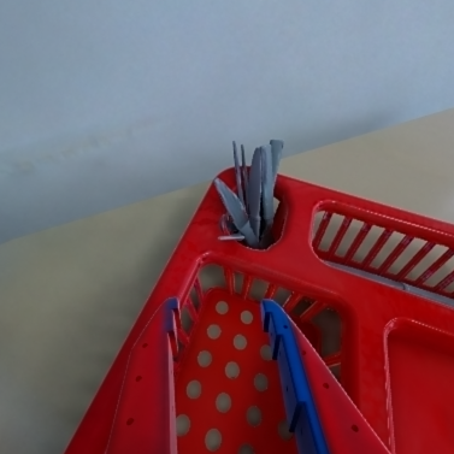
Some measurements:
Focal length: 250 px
Required end-effector translation to the grey knife at 231,199 (millimeters)? Format: JSON Use signs: + is right and up and forward.
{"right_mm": 5, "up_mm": 10, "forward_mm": 76}
am i left of the grey utensil at 265,187
Format: JSON
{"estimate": true}
How far left or right of the fingertips is the spot at 271,258 (millimeters)? Format: JSON Use signs: + is right.
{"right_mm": 30}
In the left-right direction, how far is the spot at 398,334 from the fingers (millimeters)? Format: JSON Positive means right.
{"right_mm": 105}
What's the forward offset of the grey utensil at 265,187 from the fingertips along the tool axis (millimeters)? Format: JSON
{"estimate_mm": 100}
Using the camera on the wrist, should the hand be nudged up or down to point right at the spot at 398,334? Format: JSON
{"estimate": "down"}
What's the approach distance from the fingertips to the spot at 271,258 (millimeters)? Format: JSON
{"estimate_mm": 50}
